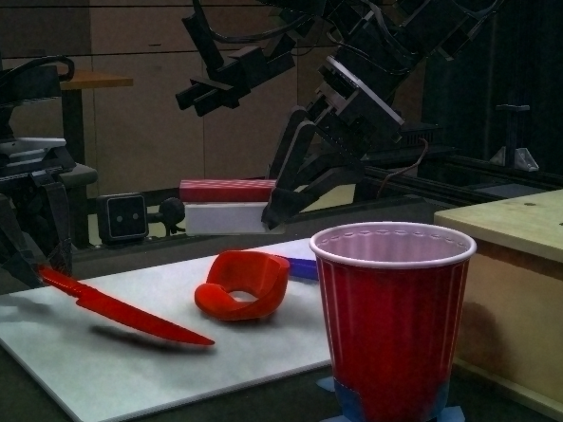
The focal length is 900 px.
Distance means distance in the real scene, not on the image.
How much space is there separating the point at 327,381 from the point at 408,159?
2.524ft

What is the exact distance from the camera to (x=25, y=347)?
662 mm

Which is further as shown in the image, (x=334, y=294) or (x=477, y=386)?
(x=477, y=386)

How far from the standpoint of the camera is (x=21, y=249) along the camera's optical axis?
0.71 metres

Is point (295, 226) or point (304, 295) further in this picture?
point (295, 226)

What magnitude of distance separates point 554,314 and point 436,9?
0.692ft

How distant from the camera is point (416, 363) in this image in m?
0.53

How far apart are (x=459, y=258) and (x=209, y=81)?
751 mm

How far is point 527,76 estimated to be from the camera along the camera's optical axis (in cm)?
125.2

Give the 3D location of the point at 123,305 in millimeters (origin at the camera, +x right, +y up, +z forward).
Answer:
(-121, -73, 691)

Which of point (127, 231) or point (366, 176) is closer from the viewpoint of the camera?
point (127, 231)

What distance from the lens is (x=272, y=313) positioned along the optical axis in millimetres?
733

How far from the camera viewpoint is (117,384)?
0.60 meters

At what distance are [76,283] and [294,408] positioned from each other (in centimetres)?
23.3

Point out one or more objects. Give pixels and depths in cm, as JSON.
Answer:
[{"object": "red cup", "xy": [407, 282], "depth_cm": 50.8}, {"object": "red utensil", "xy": [97, 304], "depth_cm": 68.2}, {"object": "orange curved toy", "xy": [254, 271], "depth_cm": 76.8}, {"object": "striped toy meat slice", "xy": [204, 189], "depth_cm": 63.4}, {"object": "toy rice block", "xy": [204, 218], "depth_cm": 63.5}]

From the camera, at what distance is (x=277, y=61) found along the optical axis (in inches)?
48.04

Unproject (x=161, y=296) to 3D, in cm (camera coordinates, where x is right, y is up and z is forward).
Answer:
(-10.3, -7.3, 77.5)

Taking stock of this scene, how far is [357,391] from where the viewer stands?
540 mm
